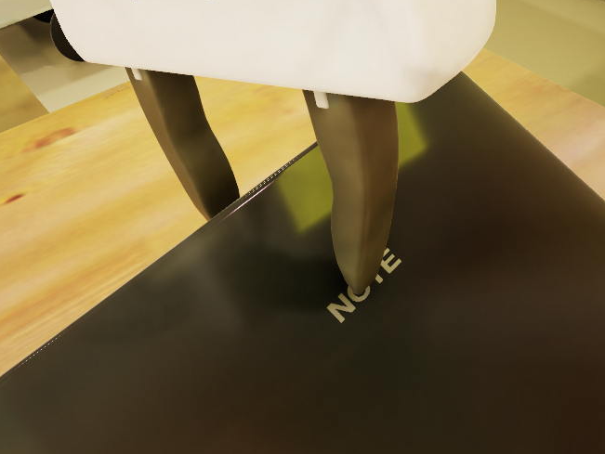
Question: Can you tell how far the surface at (x=241, y=157) is from the camera?
Answer: It's 448 mm away.

Question: Next: depth of the surface at (x=320, y=236) minus depth of the surface at (x=77, y=425).
Answer: Roughly 59 mm.

Question: the surface at (x=513, y=341) or the surface at (x=552, y=205) nearer to camera
Answer: The surface at (x=513, y=341) is in front.

Question: Give me the range from the camera to the surface at (x=182, y=392).
Answer: Roughly 210 mm from the viewpoint.

Question: How far does the surface at (x=435, y=151) lie from the point of view of this shot?
Answer: The surface at (x=435, y=151) sits about 296 mm away.

